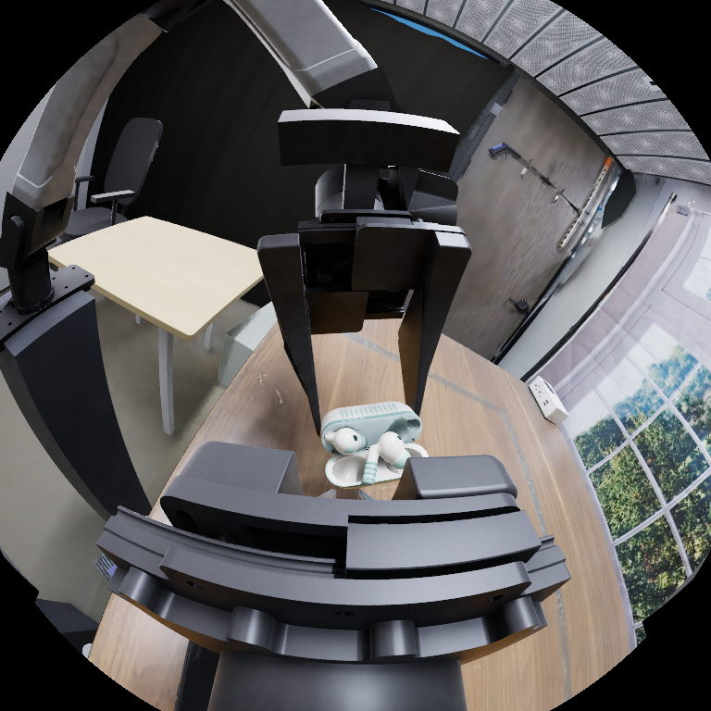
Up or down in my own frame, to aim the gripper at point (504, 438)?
It's down.

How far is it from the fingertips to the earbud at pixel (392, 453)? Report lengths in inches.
About 1.5 inches straight-line.

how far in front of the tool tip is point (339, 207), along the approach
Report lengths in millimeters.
Around 91 millimeters forward.

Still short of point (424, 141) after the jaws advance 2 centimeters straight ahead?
yes

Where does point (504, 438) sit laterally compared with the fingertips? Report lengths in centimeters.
26.6 centimeters right or so.

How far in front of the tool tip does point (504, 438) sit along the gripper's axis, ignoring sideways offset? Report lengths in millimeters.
It's 246 millimeters.

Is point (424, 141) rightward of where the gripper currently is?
yes

